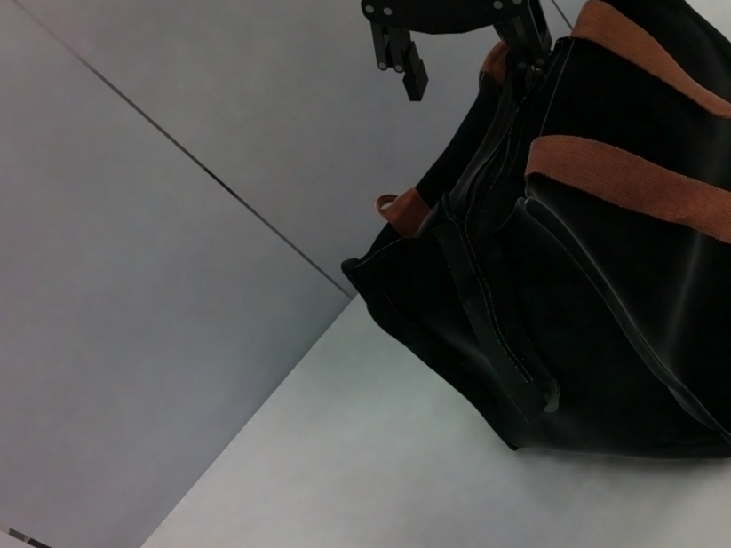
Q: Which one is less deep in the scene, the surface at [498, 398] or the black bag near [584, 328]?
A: The black bag near [584, 328].
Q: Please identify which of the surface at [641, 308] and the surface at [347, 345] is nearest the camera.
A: The surface at [641, 308].
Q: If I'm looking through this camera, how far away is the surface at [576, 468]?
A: 39.6 cm.
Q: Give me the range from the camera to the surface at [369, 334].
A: About 67.2 cm.
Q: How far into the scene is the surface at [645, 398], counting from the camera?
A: The depth is 33.0 cm.
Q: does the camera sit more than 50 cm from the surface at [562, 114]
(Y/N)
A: N.
